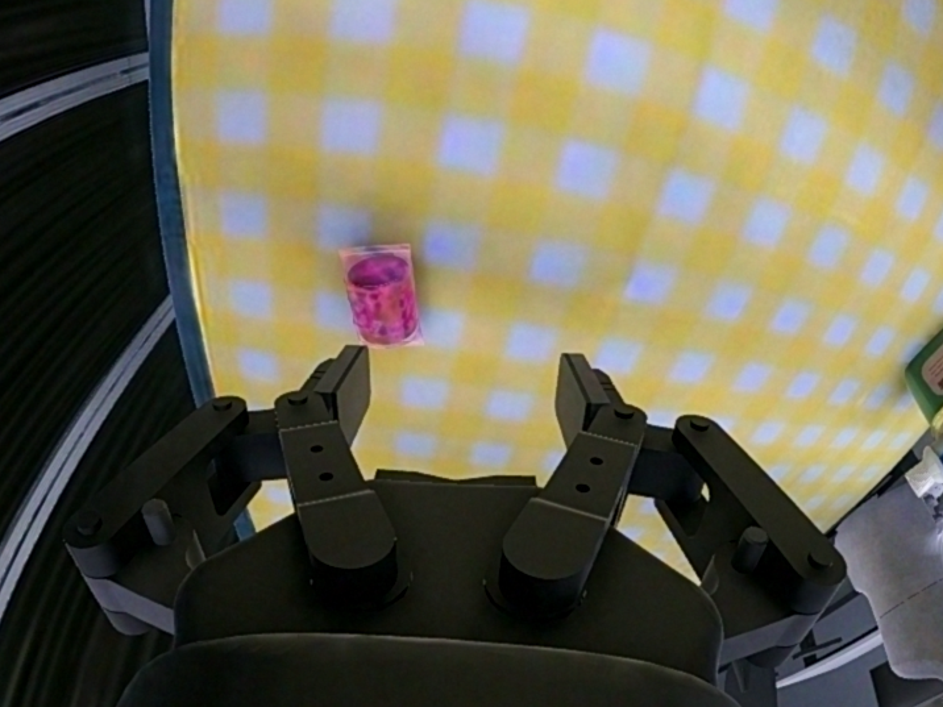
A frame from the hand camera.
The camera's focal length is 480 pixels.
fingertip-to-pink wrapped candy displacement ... 0.036 m to the left, 0.001 m up, 0.074 m forward.
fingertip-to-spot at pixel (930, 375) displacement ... 0.374 m to the right, 0.051 m down, 0.097 m forward.
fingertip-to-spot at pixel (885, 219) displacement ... 0.260 m to the right, 0.062 m up, 0.088 m forward.
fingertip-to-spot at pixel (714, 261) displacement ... 0.136 m to the right, 0.024 m up, 0.100 m forward.
